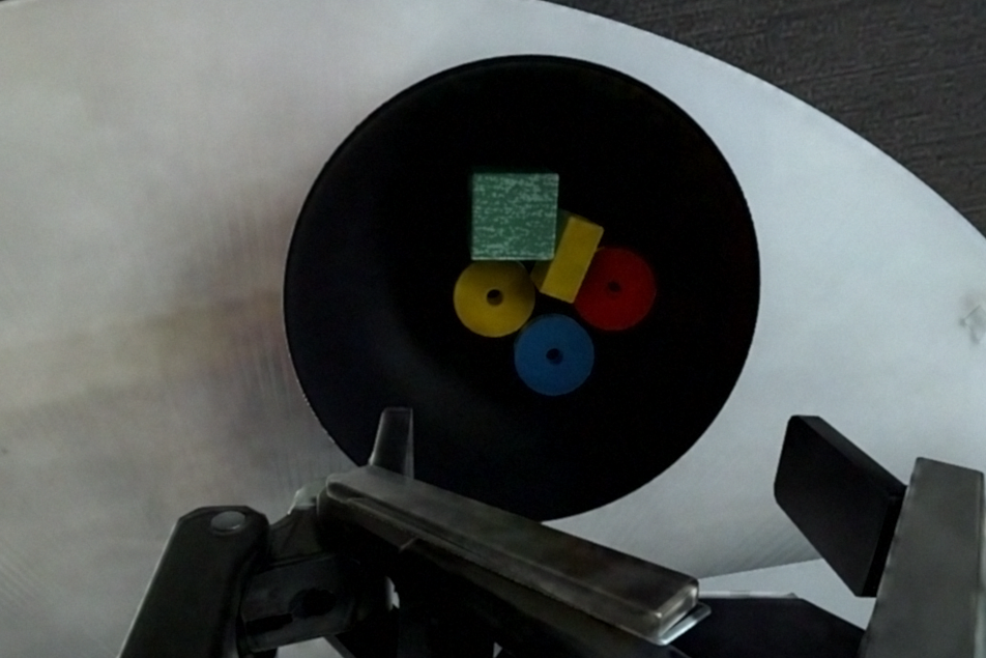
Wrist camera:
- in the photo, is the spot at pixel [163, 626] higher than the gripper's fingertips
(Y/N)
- N
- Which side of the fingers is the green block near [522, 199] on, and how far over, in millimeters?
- Left: 4 millimeters
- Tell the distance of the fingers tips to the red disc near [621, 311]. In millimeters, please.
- Approximately 139 millimeters
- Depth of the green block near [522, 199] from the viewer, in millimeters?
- Approximately 271 millimeters
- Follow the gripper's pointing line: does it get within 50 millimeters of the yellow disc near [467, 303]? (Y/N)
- Y
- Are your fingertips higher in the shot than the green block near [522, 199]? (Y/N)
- N
